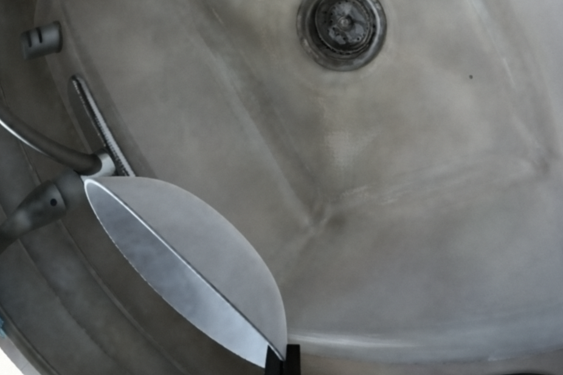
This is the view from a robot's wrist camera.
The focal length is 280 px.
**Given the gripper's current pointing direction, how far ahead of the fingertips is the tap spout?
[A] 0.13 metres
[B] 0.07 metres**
B

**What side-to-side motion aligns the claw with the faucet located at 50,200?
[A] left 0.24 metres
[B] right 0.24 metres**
A

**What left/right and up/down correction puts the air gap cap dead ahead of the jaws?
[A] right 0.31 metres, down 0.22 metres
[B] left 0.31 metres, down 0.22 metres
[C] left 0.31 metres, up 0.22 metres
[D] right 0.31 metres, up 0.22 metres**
C

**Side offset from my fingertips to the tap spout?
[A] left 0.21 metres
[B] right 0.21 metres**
A

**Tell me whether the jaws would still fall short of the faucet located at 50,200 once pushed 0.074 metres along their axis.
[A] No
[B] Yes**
B

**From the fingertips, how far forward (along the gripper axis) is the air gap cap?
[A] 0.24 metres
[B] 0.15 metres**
B

